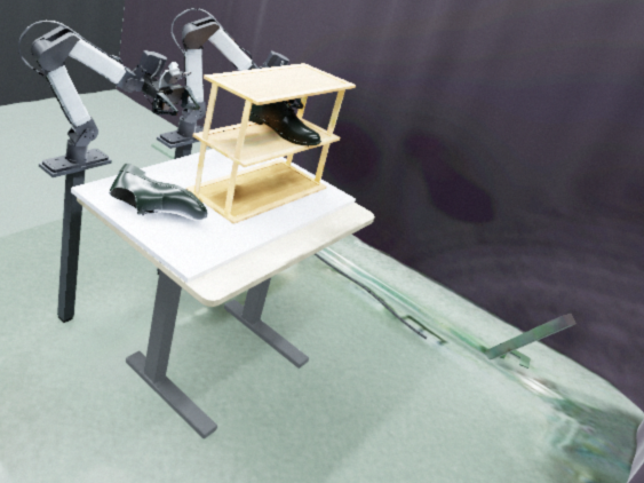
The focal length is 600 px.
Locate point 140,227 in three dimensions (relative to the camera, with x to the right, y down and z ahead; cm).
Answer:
(-50.4, -3.7, 163.6)

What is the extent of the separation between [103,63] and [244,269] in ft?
2.366

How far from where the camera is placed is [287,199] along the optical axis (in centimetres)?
196.0

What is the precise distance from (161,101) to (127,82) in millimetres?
118

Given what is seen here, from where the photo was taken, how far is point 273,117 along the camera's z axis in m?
1.892

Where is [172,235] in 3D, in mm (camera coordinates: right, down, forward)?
(-415, -16, 1645)

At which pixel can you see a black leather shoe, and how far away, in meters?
(140,195), 1.639 meters

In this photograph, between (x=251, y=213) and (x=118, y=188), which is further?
(x=251, y=213)

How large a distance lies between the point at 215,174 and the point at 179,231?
15.27 inches

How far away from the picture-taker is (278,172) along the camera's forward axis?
6.940ft

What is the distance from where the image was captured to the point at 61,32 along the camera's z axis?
1584 millimetres

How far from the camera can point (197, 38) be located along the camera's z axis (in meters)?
1.910

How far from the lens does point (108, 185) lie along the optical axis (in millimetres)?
1766

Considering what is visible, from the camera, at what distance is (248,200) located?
1896mm

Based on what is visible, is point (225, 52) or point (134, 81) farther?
point (225, 52)

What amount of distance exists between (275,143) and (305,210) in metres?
0.245

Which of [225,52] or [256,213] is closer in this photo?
[256,213]

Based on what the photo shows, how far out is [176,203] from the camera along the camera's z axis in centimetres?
166.1
